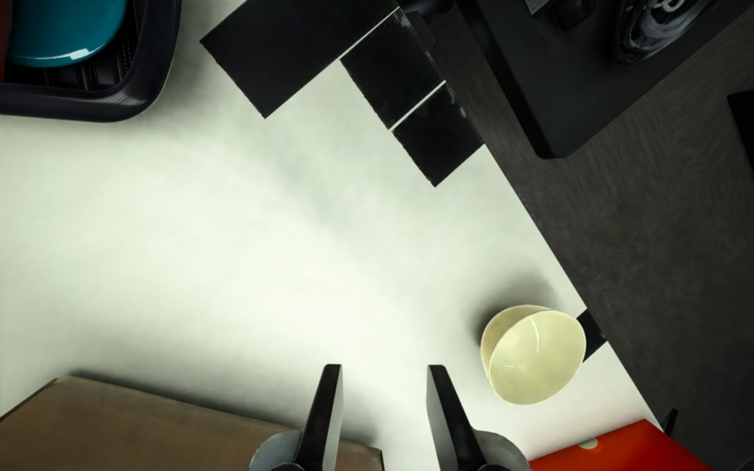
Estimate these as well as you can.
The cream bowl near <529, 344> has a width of 84mm.
